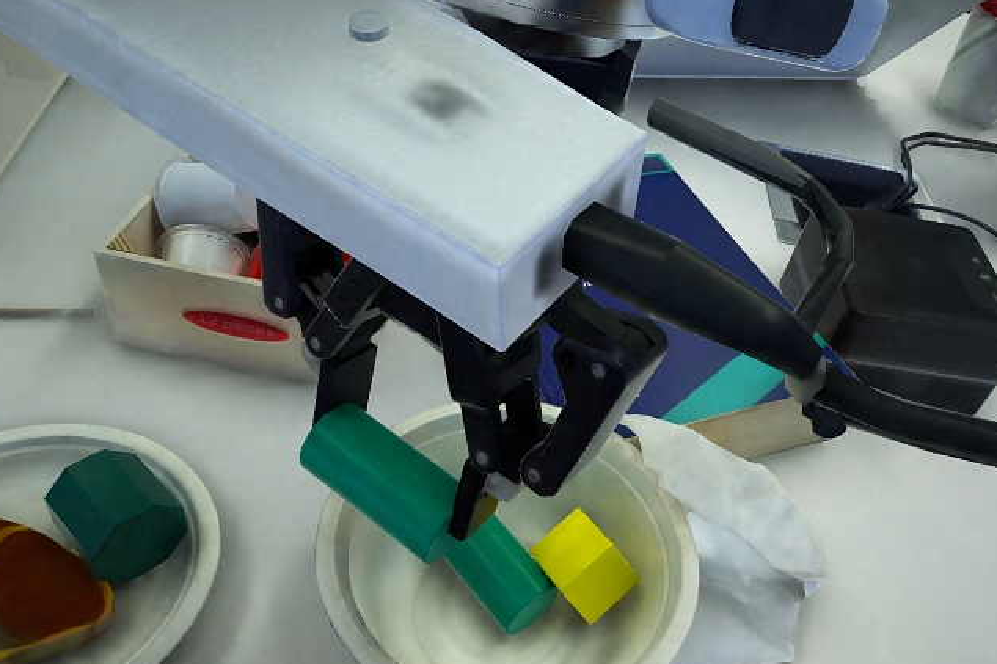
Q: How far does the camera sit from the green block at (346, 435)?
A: 293 mm
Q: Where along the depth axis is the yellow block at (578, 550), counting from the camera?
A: 359 mm
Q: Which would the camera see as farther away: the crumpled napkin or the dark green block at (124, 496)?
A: The crumpled napkin
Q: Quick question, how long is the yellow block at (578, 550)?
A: 42 mm
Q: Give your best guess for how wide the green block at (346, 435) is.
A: 28 mm
